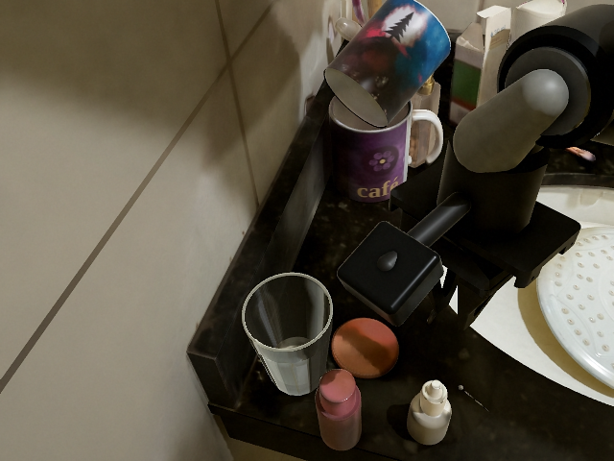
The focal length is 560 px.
[request] depth check: the blue printed container at pixel column 398, row 72 vs the point at column 143, row 14, which is farther
[reply] the blue printed container at pixel column 398, row 72
[request] What's the straight distance from the reddish-orange disc at pixel column 352, row 353 over to the blue printed container at pixel column 398, row 72?
[reply] roughly 9.8 in
[request] How far back from the point at column 105, row 347 is the clear drinking glass at pixel column 293, row 350 along the optical axis?
[reply] roughly 3.2 in
